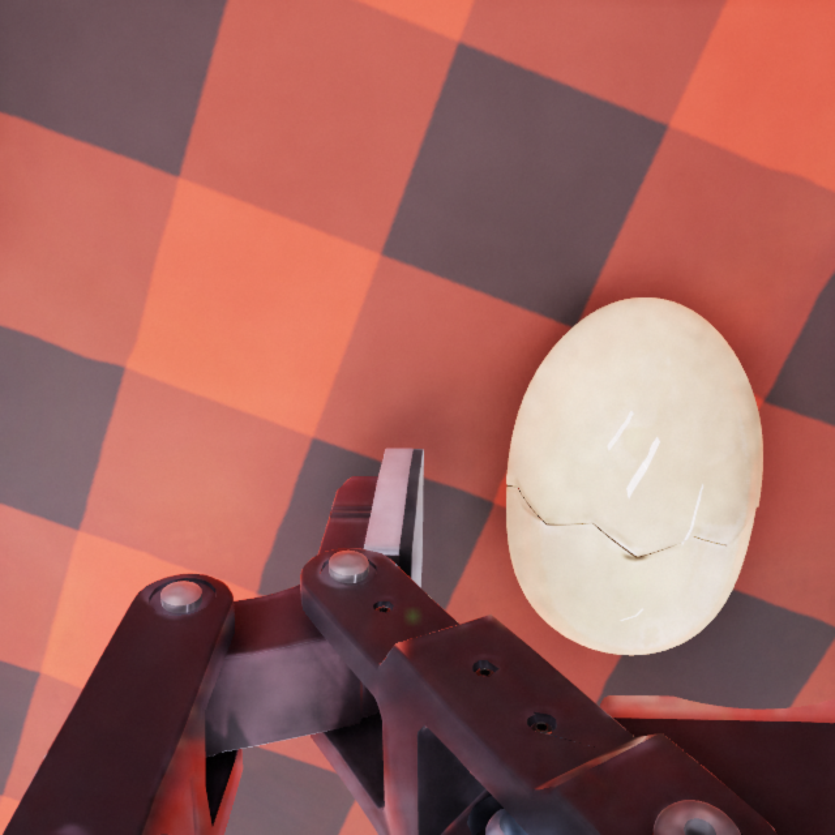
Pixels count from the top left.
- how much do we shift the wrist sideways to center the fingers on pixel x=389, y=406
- Left: 4.5 centimetres
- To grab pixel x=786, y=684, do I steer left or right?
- Right
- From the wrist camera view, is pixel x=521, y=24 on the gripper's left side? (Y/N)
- Y
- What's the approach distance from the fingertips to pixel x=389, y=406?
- 2.4 centimetres
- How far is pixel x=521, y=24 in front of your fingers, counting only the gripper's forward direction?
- 2.4 centimetres
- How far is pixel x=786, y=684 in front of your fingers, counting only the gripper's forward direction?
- 2.3 centimetres
